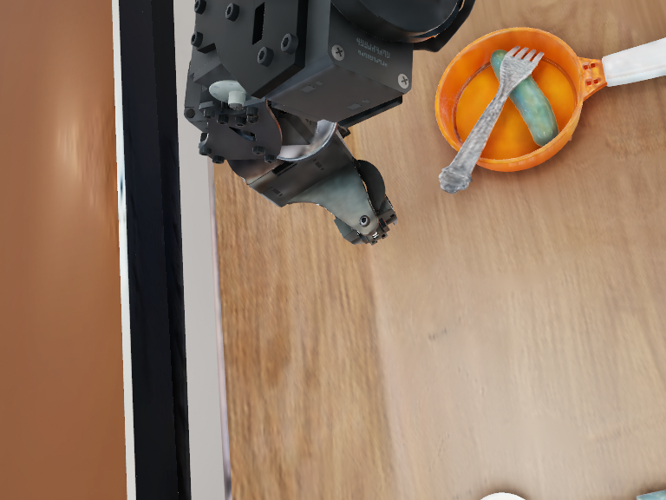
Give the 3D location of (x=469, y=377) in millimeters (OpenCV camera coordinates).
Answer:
(85, 79, 398)

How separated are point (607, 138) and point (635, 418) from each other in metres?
0.167

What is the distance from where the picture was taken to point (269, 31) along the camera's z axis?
17.1cm

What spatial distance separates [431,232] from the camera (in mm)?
429

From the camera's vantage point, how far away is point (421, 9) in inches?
6.35

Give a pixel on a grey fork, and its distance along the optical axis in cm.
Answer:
[463, 161], 39.6 cm

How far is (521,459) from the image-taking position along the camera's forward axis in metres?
0.375

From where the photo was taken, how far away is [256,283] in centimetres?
47.8

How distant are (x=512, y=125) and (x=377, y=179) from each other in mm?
143

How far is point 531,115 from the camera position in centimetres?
39.8

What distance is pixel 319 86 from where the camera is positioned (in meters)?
0.167

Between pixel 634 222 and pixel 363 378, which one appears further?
pixel 363 378

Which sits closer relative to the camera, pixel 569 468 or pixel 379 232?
pixel 379 232

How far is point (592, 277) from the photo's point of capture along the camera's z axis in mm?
381

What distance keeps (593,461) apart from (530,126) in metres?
0.201

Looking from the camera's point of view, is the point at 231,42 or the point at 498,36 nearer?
the point at 231,42

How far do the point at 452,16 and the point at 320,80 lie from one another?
4.2cm

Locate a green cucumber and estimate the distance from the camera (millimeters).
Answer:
[545,128], 392 millimeters

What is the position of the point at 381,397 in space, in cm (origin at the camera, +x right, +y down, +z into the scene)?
(3.1, 9.6, 41.8)
